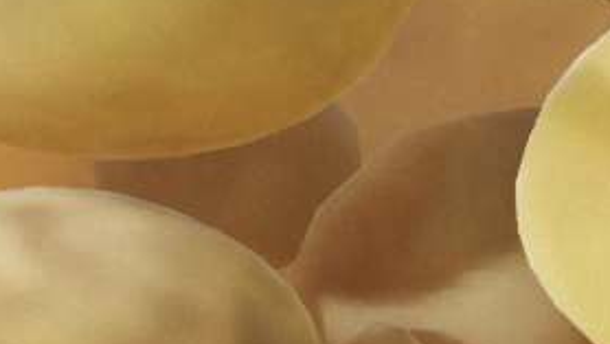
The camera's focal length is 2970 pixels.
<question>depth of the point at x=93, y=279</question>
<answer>Roughly 30.1 cm</answer>
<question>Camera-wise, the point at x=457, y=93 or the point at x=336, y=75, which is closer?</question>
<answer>The point at x=336, y=75</answer>
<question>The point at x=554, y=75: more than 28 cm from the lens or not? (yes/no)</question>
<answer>Yes</answer>
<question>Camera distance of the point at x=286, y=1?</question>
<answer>Roughly 31.7 cm</answer>
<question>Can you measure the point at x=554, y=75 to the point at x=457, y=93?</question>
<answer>Roughly 1.4 cm</answer>
